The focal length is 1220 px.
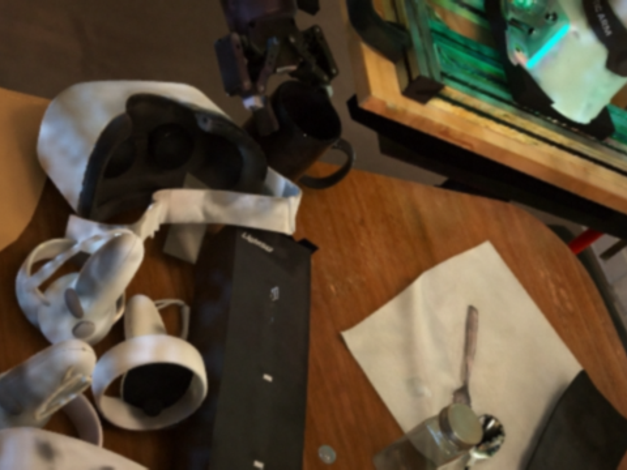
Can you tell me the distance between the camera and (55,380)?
87.2 cm

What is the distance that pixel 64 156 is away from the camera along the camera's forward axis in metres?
1.066

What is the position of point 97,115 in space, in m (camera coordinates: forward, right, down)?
(1.066, -0.187, -0.103)

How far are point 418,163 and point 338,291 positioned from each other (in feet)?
1.170

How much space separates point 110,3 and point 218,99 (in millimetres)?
304

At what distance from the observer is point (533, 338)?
1.436 m

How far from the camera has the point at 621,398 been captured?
148.1cm

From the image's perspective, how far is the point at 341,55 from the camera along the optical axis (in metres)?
3.047

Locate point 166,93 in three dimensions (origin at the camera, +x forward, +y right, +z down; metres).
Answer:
(1.134, -0.135, -0.131)

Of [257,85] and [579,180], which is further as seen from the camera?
[579,180]

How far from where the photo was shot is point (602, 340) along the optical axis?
1530 millimetres

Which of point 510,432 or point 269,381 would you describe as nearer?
point 269,381

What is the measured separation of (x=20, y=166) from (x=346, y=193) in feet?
1.334

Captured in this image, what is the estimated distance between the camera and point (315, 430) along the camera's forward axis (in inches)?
44.90

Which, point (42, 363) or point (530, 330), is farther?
point (530, 330)

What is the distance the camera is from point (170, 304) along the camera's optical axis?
1.119 metres

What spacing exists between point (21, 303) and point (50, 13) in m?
1.573

